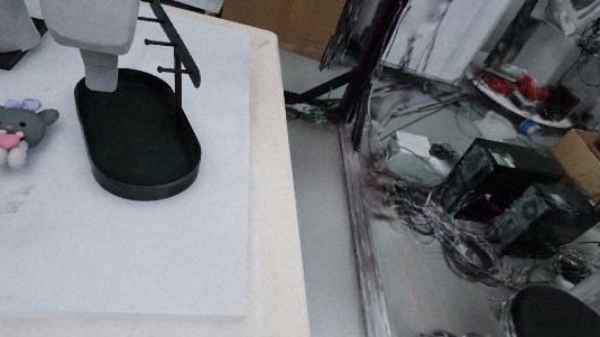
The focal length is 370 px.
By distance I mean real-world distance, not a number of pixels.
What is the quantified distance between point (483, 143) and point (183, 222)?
141.9 centimetres

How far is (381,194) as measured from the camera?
65.95 inches

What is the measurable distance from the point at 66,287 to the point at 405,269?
1210 mm

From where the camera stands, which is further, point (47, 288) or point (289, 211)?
point (289, 211)

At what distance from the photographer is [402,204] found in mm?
1604

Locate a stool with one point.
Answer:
[536,325]

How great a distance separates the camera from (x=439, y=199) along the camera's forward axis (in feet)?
5.687

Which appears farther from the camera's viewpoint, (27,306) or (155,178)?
(155,178)

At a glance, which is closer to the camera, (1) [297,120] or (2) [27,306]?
(2) [27,306]

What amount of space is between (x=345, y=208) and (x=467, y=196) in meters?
0.533

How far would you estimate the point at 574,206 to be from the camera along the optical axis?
143.3 centimetres

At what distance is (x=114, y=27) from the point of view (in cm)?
18.5

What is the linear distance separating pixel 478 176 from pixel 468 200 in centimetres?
15.9

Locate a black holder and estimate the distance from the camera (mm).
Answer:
(135, 133), 616 mm

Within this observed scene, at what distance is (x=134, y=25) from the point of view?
18.8 cm

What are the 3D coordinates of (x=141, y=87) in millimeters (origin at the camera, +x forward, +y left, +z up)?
(707, 298, 153)

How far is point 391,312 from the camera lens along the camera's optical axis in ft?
4.090

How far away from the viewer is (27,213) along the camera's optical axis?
473 millimetres

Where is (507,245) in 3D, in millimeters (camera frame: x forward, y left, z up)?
(1536, -894, -333)
